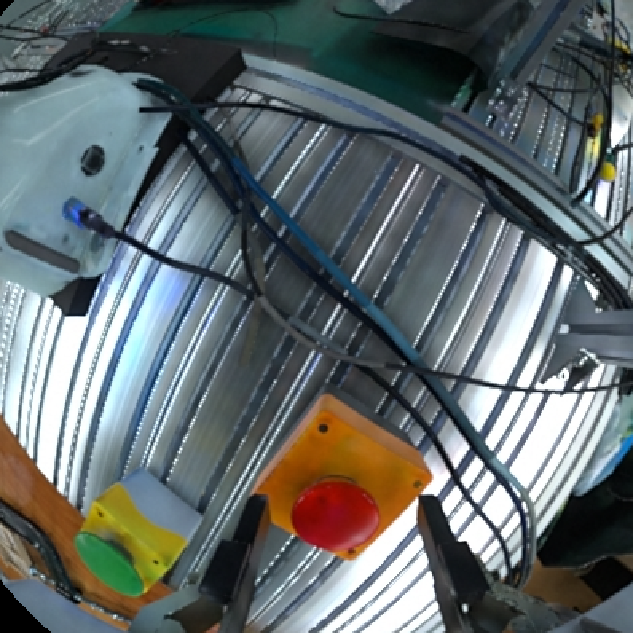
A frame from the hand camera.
<question>What's the depth of the spot at pixel (563, 94) in this frame?</question>
<answer>About 227mm from the camera.</answer>
<question>Which is nearer to us in this shot, the yellow box at (125, 539) or the spot at pixel (501, 402)?</question>
<answer>The yellow box at (125, 539) is nearer.</answer>
<question>From the viewpoint of this shot, is the orange box at (343, 475) under 100mm away?</question>
<answer>no</answer>
<question>the camera and the spot at pixel (246, 150) less than 100mm apart?</question>
<answer>no</answer>
